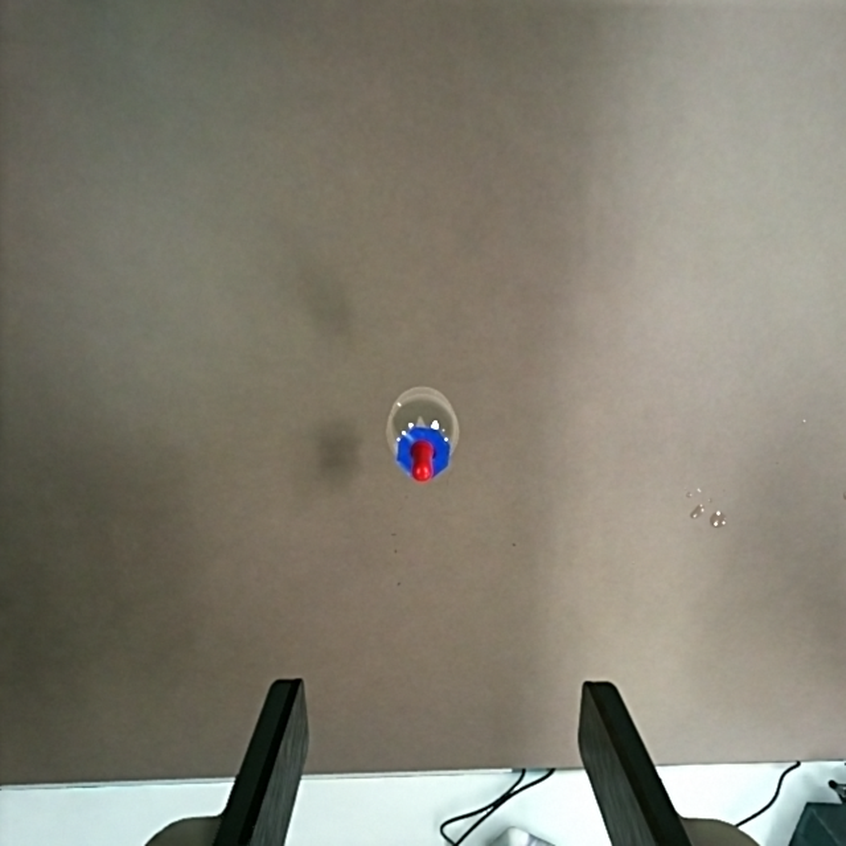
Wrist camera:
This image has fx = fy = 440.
1. What's the horizontal offset of the red rounded rod at (x=419, y=460) from the tool tip in this view?
Left: 0.7 centimeters.
2. What's the horizontal offset of the spot at pixel (x=570, y=0) from the tool tip in this view?
Options: left: 10.2 centimeters | right: 10.2 centimeters
right: 10.2 centimeters
3. What's the horizontal offset of the spot at pixel (x=304, y=105) from the tool tip in this view?
Options: left: 9.5 centimeters | right: 9.5 centimeters
left: 9.5 centimeters
4. What's the horizontal offset of the spot at pixel (x=537, y=204) from the tool tip in this view?
Options: left: 8.7 centimeters | right: 8.7 centimeters
right: 8.7 centimeters
5. Give the distance from the end effector fingertips to the clear bottle at (x=431, y=424).
Options: 22.2 centimeters | 43.7 centimeters
22.2 centimeters
6. How far must the end effector move forward until its tips are level with the red rounded rod at (x=419, y=460)?
Options: 3.4 centimeters | 15.7 centimeters | 7.3 centimeters | 34.0 centimeters
15.7 centimeters
7. Question for the scene: gripper goes 14 centimeters ahead in its facing direction — is the spot at pixel (x=537, y=204) still beyond it?
Options: No | Yes
Yes
